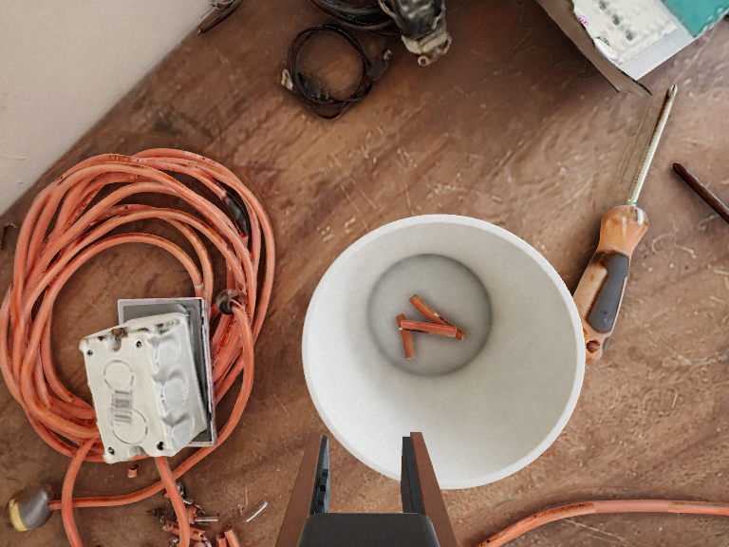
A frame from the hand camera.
Give the depth of the spot at column 125, row 102 relative to the camera.
320 millimeters.

What's the depth of the cream margarine tub at column 514, row 311 in this frame?
234 millimeters.

Say how far the spot at column 605, row 434 is from the cream margarine tub at column 514, row 311.
141 millimeters.

Which one's further back, the spot at column 657, row 73 or the spot at column 442, row 481?
The spot at column 657, row 73.

In this image, is the spot at column 257, row 141 over 700 millimeters away from the camera?
Nope.

Not the pixel distance, the real one: how far is the spot at column 257, row 141 from the spot at column 442, row 481?
283 millimeters.

i need the depth for the spot at column 605, row 434
278 millimeters.

